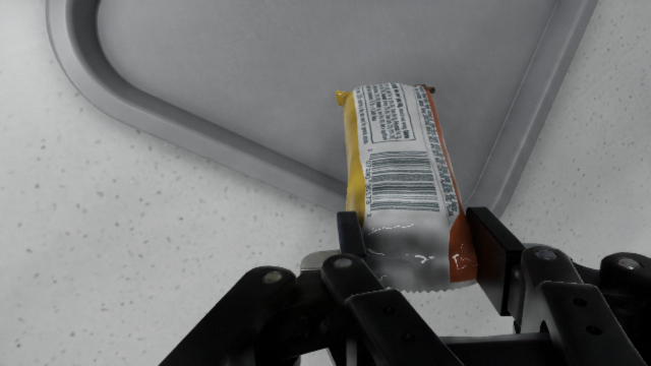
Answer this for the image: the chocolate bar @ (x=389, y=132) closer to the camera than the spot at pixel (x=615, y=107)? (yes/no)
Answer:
Yes.
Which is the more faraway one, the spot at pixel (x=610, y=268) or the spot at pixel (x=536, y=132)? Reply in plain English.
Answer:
The spot at pixel (x=536, y=132) is further away.
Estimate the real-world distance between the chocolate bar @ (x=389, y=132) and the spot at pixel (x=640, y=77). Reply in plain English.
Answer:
299 millimetres or so.
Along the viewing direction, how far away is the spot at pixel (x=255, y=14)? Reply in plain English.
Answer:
273 millimetres from the camera.
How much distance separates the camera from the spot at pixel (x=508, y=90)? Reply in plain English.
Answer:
Roughly 334 millimetres from the viewpoint.
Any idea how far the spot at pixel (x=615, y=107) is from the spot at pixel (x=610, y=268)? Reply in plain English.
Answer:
About 311 millimetres.
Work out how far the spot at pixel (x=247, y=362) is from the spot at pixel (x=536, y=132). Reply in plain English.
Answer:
Roughly 291 millimetres in a straight line.
